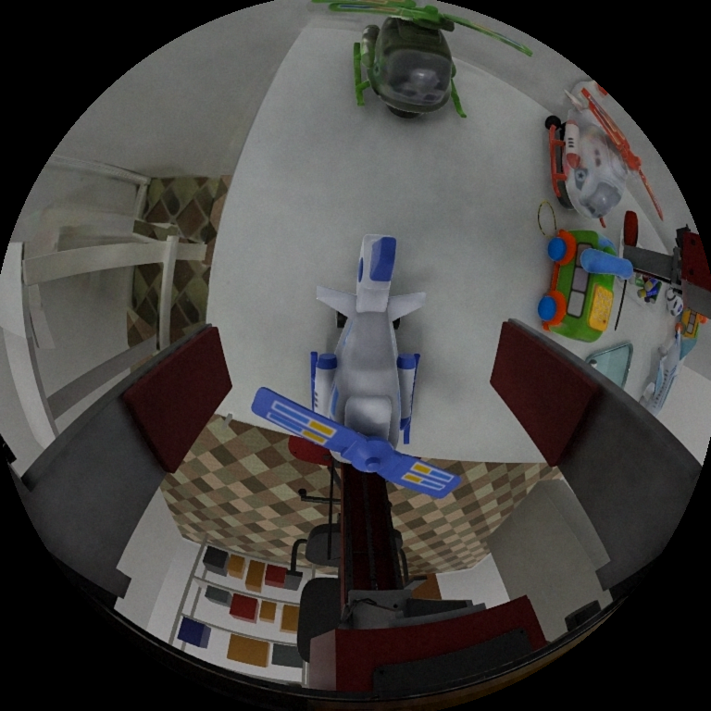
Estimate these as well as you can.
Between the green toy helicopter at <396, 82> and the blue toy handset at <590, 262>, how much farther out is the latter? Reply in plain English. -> About 39 mm.
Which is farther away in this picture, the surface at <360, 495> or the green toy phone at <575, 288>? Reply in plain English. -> The surface at <360, 495>.
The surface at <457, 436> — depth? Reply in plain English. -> Depth: 278 mm.
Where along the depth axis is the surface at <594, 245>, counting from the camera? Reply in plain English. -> Roughly 144 mm from the viewpoint.
